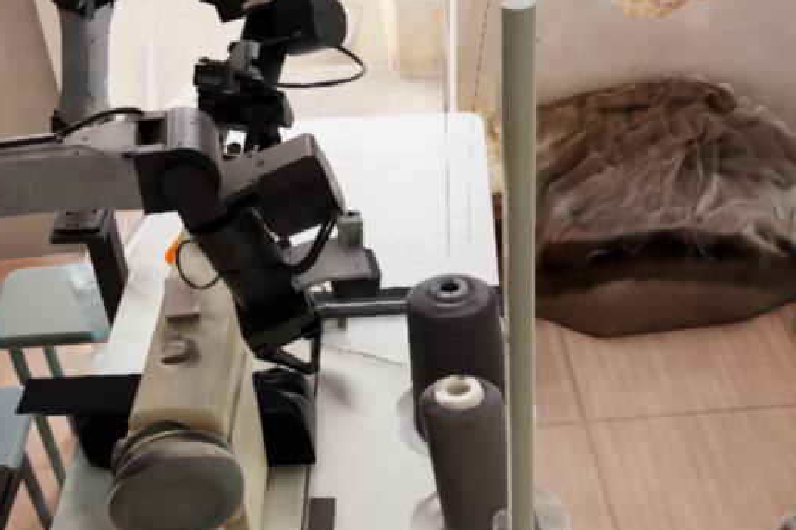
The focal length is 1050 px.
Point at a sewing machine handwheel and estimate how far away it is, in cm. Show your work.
Position in the image: (175, 461)
Endpoints: (117, 469), (239, 508)
Size in the image = √((239 - 117)² + (508 - 469)²) = 128 px
Physical size ≈ 11.3 cm
Depth = focal length · physical size / size in the image = 1050 · 11.3 / 128 = 92.7 cm
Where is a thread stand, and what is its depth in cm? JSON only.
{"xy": [518, 217], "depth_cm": 54.9}
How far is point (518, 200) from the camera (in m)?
0.542
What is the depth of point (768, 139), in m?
2.473
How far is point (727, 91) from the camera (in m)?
2.522
